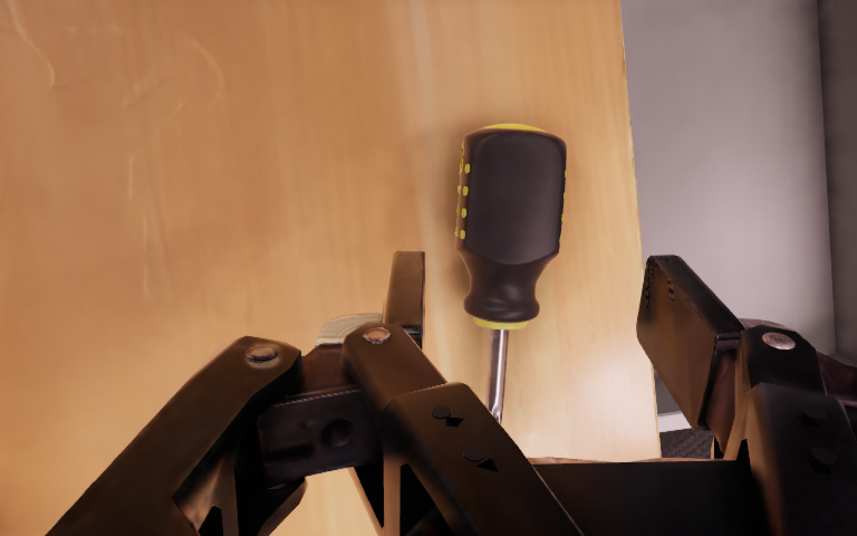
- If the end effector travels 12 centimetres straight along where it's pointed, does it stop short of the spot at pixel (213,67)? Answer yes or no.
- No.
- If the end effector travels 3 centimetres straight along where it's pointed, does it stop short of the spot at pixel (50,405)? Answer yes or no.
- Yes.
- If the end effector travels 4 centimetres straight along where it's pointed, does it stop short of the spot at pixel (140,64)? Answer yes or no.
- Yes.
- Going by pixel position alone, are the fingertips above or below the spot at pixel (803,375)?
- Above.
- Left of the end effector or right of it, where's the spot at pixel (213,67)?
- Left.
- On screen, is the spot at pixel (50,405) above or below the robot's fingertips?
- Below.
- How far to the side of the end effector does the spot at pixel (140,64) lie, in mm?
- Left: 115 millimetres.
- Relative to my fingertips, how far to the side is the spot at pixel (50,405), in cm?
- Left: 15.3 centimetres.
